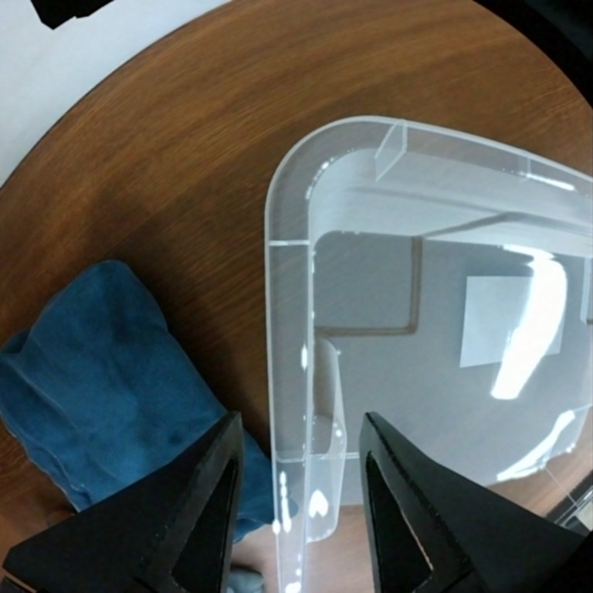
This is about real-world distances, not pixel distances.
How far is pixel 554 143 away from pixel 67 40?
0.42 m

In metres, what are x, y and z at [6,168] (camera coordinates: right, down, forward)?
(-0.272, -0.120, 0.173)

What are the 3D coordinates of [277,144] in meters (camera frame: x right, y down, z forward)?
(-0.013, -0.105, 0.192)

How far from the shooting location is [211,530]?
2.57 inches

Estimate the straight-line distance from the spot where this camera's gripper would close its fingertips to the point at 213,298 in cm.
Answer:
13.2

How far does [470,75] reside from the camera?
0.18 m

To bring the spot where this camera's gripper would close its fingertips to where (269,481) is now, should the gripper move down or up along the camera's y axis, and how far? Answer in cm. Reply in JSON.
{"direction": "down", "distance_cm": 9.3}

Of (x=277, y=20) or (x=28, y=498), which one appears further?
(x=28, y=498)

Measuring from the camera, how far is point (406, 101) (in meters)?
0.19

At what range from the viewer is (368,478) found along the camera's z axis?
7.8 centimetres

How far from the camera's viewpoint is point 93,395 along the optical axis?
0.14m

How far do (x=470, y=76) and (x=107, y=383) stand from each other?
1.169 ft

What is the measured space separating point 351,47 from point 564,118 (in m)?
0.24

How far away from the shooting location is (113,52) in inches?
6.22

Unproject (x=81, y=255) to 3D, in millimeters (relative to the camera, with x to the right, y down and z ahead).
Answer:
(-170, -33, 197)

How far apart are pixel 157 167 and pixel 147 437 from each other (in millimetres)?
183

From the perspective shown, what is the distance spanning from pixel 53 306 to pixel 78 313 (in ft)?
0.08

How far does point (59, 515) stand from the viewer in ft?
0.68

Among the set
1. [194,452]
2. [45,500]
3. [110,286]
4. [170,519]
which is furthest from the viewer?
[45,500]

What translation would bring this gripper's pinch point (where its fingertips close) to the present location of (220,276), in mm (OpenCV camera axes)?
(-54, -57, 108)

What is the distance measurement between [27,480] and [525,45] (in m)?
0.78

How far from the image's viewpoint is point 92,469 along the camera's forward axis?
15.8 cm

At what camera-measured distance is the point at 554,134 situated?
0.19 meters

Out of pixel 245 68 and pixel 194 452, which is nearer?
pixel 194 452

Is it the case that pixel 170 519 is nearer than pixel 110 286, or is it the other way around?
pixel 170 519

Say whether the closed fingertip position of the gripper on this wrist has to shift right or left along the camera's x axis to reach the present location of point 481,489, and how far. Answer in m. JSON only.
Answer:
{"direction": "right", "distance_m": 0.033}

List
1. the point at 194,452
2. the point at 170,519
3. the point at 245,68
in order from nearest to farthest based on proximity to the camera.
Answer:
the point at 170,519 < the point at 194,452 < the point at 245,68
